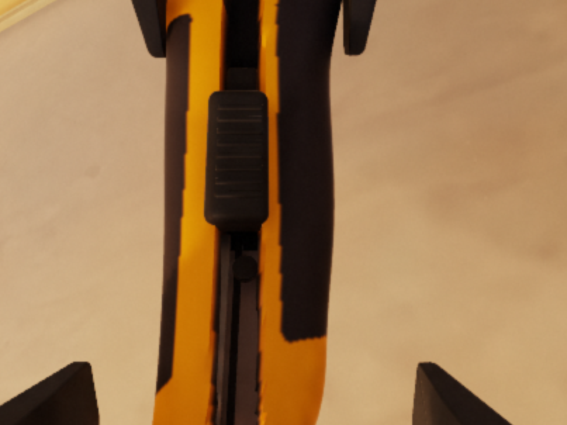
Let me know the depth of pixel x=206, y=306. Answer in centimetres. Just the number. 11.0
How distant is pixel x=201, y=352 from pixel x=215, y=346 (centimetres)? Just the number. 0.3
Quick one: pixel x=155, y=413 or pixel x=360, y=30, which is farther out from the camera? pixel x=360, y=30
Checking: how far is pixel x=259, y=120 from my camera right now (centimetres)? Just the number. 12.1
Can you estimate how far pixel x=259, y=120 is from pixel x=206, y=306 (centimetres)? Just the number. 3.7
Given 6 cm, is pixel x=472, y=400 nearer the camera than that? No.
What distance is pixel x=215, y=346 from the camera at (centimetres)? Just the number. 11.0
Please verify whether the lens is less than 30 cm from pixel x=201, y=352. Yes.
